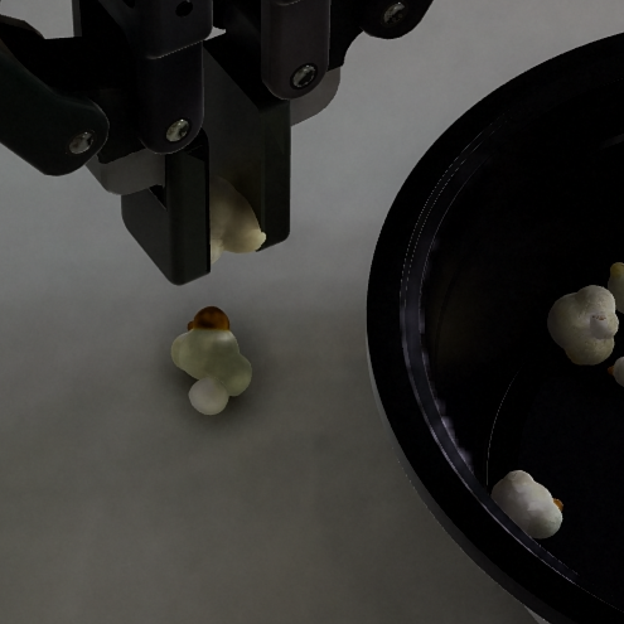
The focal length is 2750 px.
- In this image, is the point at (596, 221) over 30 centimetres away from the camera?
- Yes.
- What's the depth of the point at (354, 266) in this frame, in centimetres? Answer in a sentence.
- The camera is separated from the point at (354, 266) by 62.3 centimetres.
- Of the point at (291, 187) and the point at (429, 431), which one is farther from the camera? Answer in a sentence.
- Seen from the camera, of the point at (429, 431) and the point at (291, 187) the further one is the point at (291, 187).
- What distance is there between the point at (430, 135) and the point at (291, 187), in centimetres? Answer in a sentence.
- The 3D distance between the point at (430, 135) and the point at (291, 187) comes to 3.7 centimetres.
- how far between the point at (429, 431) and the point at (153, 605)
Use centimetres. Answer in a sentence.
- A string stretched from the point at (429, 431) to the point at (153, 605) would measure 7.7 centimetres.
